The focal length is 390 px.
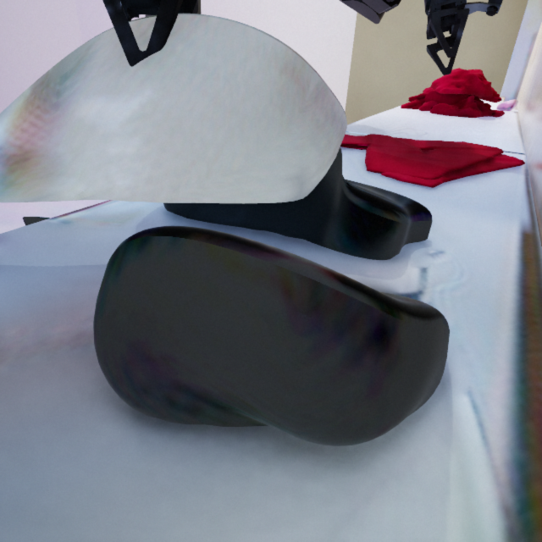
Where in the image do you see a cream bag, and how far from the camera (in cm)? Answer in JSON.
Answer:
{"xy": [231, 112], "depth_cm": 26.3}

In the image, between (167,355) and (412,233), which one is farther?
(412,233)

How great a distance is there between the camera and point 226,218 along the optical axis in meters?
0.380

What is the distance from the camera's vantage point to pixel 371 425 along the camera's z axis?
14.8 cm

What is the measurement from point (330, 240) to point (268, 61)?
153 millimetres

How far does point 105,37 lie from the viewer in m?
0.268

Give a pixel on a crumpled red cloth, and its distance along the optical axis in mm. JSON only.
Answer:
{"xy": [461, 103], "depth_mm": 1280}

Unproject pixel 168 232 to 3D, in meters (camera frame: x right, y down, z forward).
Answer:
(-0.044, -0.016, 0.167)

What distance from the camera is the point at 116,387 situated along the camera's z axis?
0.172m

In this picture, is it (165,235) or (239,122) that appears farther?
(239,122)

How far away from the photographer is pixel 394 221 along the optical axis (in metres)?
0.331

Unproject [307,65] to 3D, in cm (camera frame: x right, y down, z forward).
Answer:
(2.6, -14.7, 27.9)

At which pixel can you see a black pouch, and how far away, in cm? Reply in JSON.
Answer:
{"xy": [318, 359], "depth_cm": 14.3}

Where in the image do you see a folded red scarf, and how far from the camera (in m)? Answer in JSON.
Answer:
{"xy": [511, 163], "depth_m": 0.672}

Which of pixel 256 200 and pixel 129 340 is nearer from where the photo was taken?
pixel 129 340

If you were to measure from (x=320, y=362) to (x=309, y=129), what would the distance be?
202mm

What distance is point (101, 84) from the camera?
0.866 ft

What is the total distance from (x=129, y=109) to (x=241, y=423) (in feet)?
0.702

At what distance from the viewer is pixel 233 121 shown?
26.5 cm

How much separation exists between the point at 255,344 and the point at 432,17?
2.792 ft

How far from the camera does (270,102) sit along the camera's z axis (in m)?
0.269
